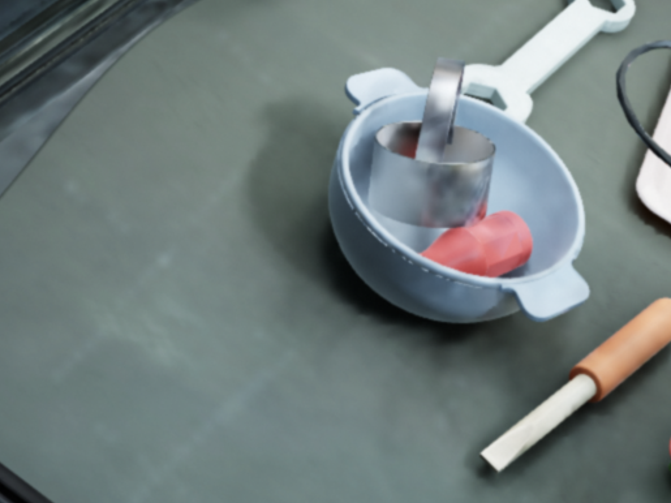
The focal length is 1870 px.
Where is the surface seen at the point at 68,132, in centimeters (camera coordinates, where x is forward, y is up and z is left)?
(89.1, 5.7, 12.7)

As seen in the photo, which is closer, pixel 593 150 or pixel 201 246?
pixel 201 246

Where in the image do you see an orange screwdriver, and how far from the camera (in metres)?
[615,360], 0.877 metres

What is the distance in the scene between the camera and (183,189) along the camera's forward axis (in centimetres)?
89.0

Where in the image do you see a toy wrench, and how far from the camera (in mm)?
(562, 44), 1033 mm

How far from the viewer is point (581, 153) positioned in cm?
99.7

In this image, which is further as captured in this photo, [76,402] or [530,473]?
[530,473]

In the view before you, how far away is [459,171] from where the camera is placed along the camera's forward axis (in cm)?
86.3

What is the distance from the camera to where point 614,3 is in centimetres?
108.5

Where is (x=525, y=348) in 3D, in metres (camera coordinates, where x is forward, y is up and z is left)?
(0.893, -0.046, -0.091)

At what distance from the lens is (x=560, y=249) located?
2.903 feet

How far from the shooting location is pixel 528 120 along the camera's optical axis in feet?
3.28

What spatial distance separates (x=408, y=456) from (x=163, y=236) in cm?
15.4

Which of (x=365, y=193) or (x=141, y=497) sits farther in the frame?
(x=365, y=193)

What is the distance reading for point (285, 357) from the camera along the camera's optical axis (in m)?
0.84

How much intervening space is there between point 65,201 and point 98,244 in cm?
2.8

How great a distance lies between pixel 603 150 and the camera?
100.4cm

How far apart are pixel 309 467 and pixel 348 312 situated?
93mm

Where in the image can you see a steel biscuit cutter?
[437, 151]

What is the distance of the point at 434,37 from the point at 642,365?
22.6 centimetres
